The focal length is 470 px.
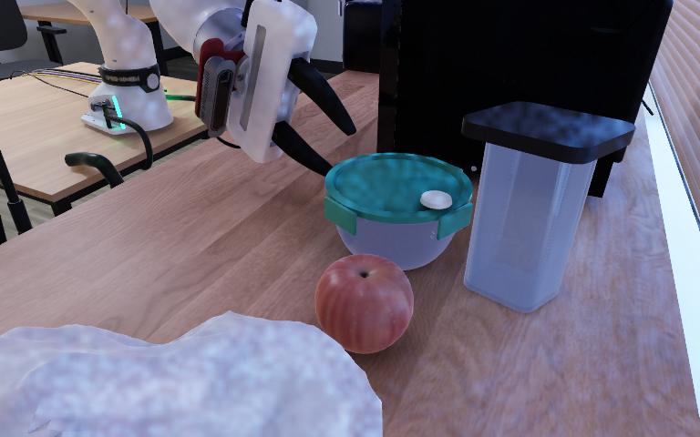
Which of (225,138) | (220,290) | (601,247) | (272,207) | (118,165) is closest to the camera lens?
(220,290)

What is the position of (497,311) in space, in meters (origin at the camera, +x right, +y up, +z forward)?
(0.129, -0.082, 0.409)

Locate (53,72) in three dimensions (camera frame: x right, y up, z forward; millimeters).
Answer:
(-962, 474, 1514)

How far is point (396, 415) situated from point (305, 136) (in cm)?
54.4

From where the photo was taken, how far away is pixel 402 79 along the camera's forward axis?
598 mm

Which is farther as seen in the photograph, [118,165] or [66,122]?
[66,122]

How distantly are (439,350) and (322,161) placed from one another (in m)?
0.27

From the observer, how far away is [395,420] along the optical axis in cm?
31.5

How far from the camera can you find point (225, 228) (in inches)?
20.67

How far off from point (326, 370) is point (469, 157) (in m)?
0.45

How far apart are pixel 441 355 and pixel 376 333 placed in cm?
6.9

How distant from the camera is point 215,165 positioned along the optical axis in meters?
0.68

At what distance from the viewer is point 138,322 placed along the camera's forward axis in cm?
39.5

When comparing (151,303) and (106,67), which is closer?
(151,303)

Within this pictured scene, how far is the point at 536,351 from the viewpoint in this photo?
14.52 inches

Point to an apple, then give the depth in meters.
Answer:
(355,289), 0.329 meters

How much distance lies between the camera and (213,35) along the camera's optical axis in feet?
1.76

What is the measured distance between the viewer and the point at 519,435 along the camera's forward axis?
306 mm
